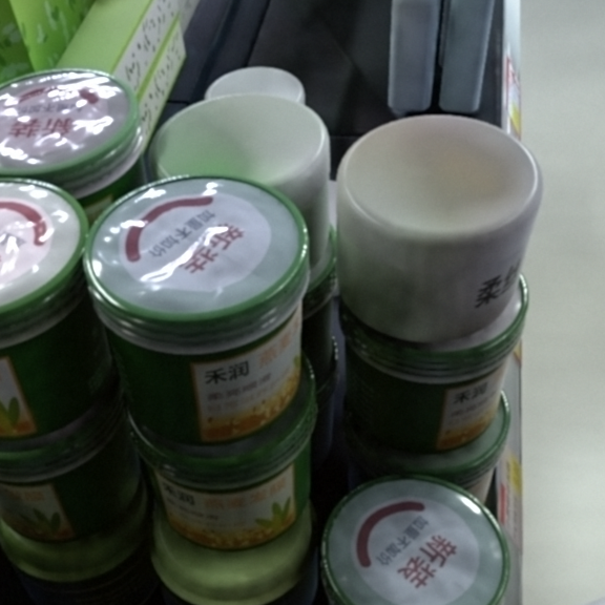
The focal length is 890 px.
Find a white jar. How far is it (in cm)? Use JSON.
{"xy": [402, 301], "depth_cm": 42.4}
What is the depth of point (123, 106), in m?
0.46
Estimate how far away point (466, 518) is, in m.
0.48
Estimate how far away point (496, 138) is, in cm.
43.0
